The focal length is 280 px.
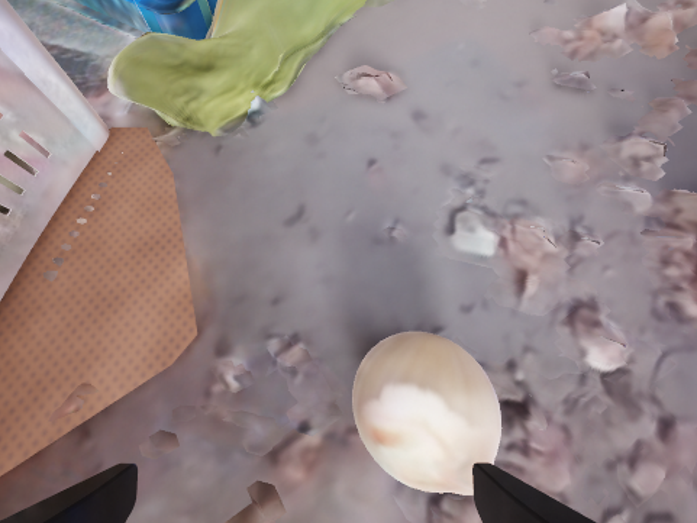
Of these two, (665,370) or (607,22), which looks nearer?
(665,370)

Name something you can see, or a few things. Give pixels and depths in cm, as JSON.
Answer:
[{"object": "flat brown sheet", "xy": [100, 318], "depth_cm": 20.2}, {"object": "yellow-green sack", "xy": [218, 73], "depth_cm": 25.0}, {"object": "dry onion skin", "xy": [378, 89], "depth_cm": 29.4}]

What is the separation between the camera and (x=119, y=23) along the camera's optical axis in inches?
11.29

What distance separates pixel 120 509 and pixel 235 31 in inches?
12.54

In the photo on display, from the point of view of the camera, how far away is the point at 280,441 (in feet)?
0.649

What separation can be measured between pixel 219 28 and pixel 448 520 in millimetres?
457

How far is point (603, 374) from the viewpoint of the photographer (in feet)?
0.790

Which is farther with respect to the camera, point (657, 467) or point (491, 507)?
point (657, 467)

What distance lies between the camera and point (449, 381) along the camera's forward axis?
147mm

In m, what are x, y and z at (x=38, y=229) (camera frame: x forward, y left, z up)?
(0.208, 0.265, 0.028)

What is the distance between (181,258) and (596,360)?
0.343 metres

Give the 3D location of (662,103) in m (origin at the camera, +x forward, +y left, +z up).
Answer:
(0.330, -0.334, 0.175)

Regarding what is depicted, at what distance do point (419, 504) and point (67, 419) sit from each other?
25.0cm

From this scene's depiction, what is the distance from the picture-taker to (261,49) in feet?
0.792

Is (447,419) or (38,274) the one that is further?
(38,274)

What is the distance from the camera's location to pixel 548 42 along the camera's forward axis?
35.6 centimetres

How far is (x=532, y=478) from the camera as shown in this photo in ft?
0.690

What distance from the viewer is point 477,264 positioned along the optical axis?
0.257 metres
